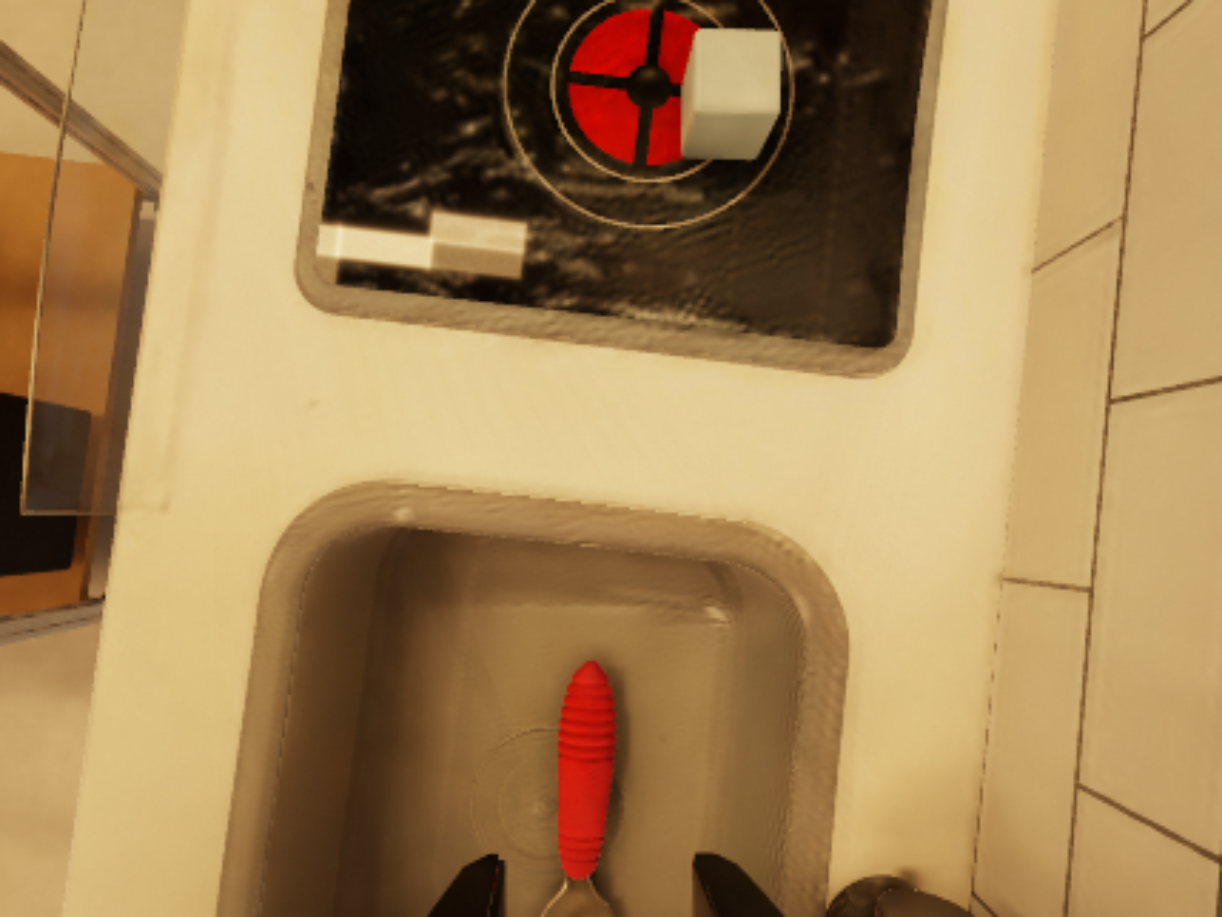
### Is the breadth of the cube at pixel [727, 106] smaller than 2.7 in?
yes

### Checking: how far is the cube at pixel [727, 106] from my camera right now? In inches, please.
6.9 in

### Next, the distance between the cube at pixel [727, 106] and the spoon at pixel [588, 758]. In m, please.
0.224 m

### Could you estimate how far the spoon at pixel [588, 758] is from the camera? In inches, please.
9.7 in

